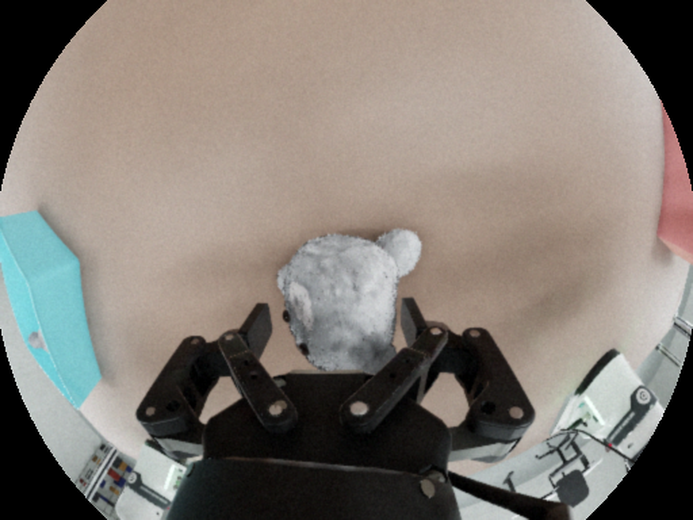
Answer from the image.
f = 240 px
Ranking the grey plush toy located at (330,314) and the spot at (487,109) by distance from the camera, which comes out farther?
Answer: the spot at (487,109)
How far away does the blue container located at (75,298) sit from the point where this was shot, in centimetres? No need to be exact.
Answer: approximately 20 centimetres
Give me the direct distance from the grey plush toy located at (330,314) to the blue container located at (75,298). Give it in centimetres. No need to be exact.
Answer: approximately 42 centimetres
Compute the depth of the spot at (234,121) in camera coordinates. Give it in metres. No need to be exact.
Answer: approximately 0.16 metres
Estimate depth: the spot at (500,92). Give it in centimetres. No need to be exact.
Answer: approximately 15 centimetres
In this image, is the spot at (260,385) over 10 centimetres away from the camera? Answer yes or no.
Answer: no
